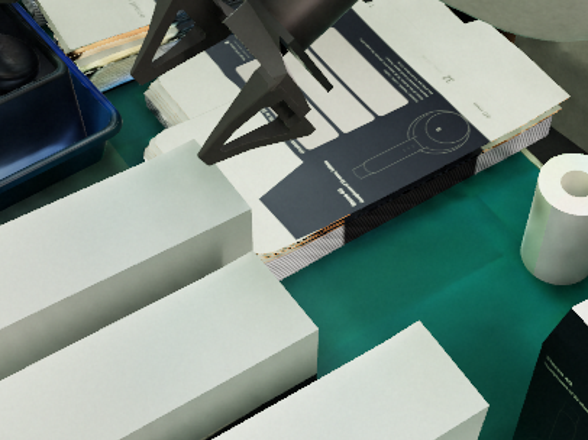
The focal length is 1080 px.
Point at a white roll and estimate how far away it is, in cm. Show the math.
Location: (559, 246)
Opposite edges: (547, 282), (587, 155)
Span in pixels = sqrt((587 - 547)**2 + (282 - 155)**2) = 133 px
Actual span ~ 14.4 cm
Distance = focal length * actual span / span in pixels = 1080 * 14.4 / 133 = 116.9 cm
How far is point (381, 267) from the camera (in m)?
1.184
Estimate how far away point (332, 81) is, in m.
1.273
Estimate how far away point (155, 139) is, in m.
1.210
